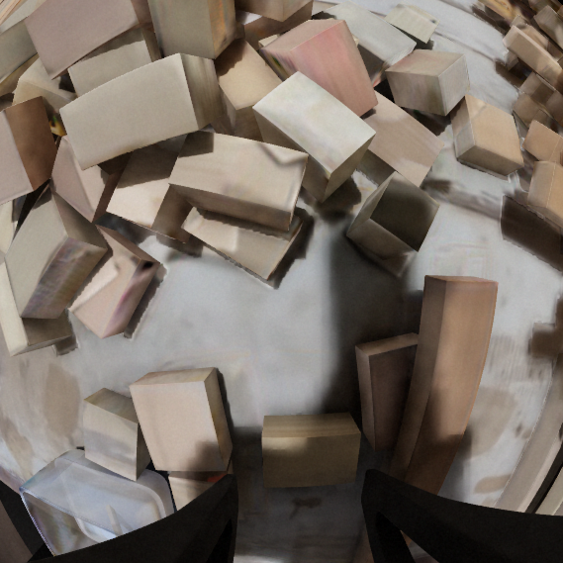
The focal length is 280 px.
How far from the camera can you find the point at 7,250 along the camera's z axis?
62 millimetres

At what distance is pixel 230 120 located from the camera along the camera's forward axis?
0.068 metres

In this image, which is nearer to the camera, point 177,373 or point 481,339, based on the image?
point 481,339

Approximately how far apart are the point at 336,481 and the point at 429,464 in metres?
0.030

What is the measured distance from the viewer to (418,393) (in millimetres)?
66

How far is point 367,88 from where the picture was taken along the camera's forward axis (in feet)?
0.215

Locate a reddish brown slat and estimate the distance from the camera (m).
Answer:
(444, 383), 0.060 m

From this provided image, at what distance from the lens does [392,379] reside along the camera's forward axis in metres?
0.074

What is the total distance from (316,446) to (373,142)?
3.63 inches

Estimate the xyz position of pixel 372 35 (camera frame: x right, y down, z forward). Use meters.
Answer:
(0.034, -0.093, 0.073)

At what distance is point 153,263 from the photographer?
83mm

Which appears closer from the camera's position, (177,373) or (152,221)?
(152,221)

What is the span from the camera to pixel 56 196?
6.0cm

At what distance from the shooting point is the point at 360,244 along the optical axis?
88 mm

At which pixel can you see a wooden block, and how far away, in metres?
(307, 459), 0.072 metres

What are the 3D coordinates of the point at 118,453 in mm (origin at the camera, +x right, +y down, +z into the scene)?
(-57, 59, 73)

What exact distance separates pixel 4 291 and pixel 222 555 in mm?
106

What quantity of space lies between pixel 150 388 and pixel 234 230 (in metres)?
0.052
